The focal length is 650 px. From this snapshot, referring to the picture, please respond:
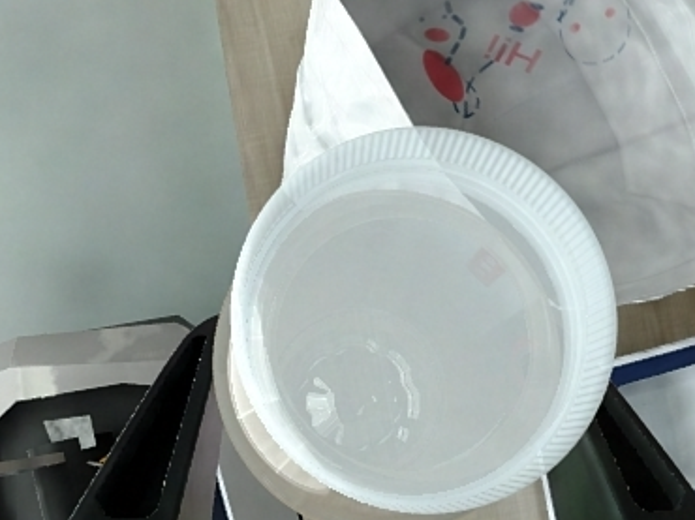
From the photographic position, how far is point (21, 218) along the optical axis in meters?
1.168

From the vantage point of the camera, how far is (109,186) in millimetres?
1187

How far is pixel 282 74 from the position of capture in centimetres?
42.4

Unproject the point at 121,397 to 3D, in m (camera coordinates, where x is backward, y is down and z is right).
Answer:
(-0.885, 0.197, -0.328)

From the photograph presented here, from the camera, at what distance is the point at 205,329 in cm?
11.7

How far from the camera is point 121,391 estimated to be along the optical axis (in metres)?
0.887

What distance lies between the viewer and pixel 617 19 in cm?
41.6

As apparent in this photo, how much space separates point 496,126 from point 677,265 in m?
0.148

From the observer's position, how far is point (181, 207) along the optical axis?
1.178 metres

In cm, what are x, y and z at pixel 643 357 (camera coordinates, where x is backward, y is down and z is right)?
(-31.7, 4.9, 15.8)

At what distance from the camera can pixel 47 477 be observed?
2.550 ft

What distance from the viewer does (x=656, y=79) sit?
405 millimetres

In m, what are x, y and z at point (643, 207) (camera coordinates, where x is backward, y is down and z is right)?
(-0.392, -0.037, 0.193)
